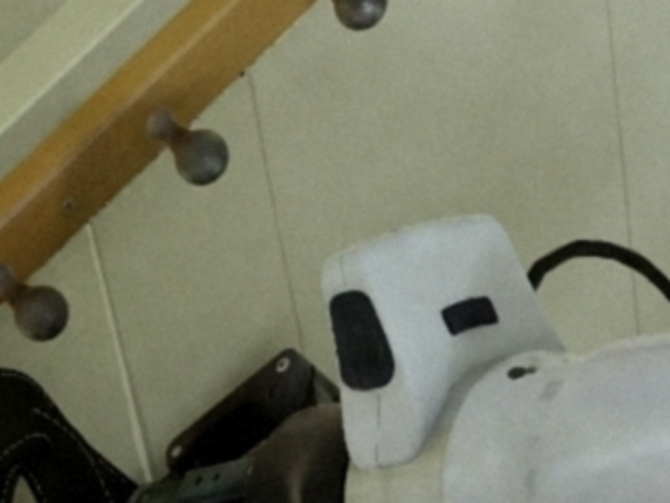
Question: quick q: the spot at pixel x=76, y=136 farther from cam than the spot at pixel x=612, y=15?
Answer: no

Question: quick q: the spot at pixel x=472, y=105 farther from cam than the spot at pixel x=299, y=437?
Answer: yes

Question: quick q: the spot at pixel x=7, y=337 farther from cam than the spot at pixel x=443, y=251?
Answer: yes

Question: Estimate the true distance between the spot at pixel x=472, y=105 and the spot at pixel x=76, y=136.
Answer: 1.1 feet

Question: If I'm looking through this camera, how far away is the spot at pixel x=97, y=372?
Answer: 6.2 feet

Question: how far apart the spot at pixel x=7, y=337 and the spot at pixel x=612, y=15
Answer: 1.2 feet

